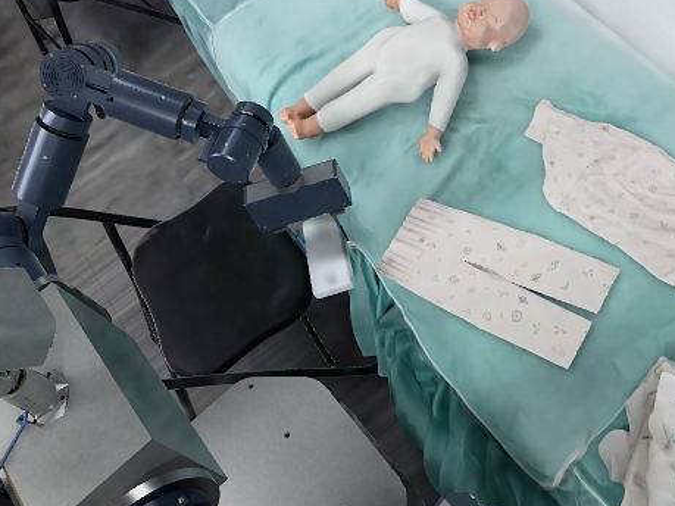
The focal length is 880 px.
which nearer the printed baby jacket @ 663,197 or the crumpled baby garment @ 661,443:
crumpled baby garment
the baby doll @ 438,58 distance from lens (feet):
5.3
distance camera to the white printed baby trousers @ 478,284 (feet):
4.8
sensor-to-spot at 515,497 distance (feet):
4.7
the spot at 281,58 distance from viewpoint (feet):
6.1
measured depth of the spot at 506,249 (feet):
4.8
